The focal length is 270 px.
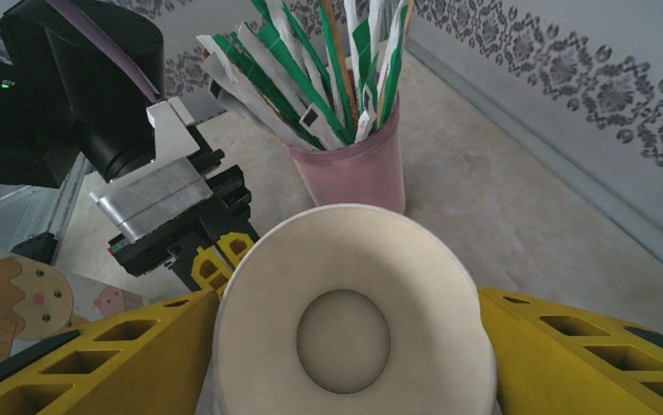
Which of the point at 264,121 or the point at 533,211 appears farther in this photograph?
the point at 533,211

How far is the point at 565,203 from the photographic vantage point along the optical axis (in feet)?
0.935

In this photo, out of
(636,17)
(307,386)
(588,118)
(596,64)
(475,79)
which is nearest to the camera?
(307,386)

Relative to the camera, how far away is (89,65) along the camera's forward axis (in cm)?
14.5

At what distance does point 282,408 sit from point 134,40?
208 mm

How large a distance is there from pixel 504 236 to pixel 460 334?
22.9 centimetres

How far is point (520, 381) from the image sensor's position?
0.069m

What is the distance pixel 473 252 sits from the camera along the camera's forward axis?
11.09 inches

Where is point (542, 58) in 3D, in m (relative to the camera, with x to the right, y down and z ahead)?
(0.244, -0.172, 0.312)

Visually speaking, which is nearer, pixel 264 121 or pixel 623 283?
pixel 264 121

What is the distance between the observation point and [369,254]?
5.30 inches

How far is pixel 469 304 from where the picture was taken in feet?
0.302

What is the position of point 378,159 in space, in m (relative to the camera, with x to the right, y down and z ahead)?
(0.037, -0.038, 0.215)

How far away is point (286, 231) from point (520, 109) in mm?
409

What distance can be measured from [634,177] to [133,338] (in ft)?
1.363

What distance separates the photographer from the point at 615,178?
0.289m

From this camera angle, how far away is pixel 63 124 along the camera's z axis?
19.3cm

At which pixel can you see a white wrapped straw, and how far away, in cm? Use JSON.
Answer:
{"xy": [246, 38], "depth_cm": 17.1}
